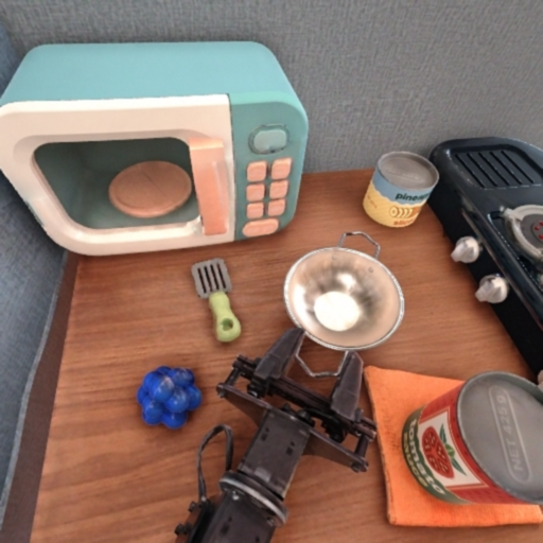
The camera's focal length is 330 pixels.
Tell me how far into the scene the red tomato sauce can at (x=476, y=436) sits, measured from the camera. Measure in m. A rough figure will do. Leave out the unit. 0.18
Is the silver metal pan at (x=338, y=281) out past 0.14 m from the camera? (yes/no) Yes
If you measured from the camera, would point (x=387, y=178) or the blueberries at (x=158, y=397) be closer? blueberries at (x=158, y=397)
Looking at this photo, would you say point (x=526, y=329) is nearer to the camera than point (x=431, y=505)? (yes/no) No
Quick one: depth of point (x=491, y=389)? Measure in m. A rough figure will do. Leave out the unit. 0.20
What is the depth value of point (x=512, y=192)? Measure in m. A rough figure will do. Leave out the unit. 0.36
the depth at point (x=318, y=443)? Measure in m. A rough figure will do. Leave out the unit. 0.20
